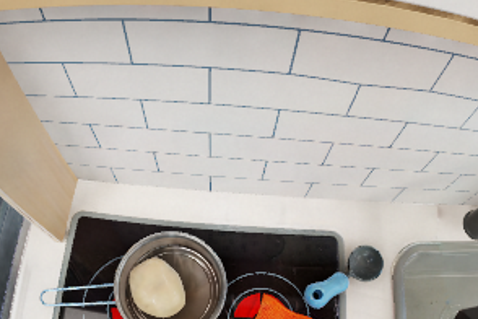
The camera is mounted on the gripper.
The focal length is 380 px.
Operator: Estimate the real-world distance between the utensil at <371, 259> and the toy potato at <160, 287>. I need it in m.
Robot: I get 0.207 m.
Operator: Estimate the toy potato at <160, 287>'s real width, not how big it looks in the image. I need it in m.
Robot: 0.042 m wide.
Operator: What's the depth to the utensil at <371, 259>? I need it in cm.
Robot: Roughly 35.2 cm from the viewpoint.
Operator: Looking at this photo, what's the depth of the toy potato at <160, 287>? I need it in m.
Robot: Somewhere near 0.301 m.
